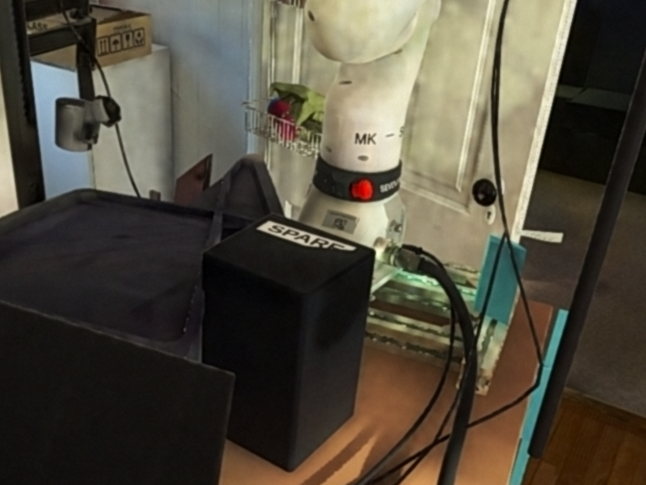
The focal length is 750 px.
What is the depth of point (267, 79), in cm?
184.9
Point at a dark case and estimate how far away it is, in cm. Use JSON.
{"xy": [307, 322], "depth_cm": 67.6}
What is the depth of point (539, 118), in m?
1.386
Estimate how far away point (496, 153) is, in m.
1.024
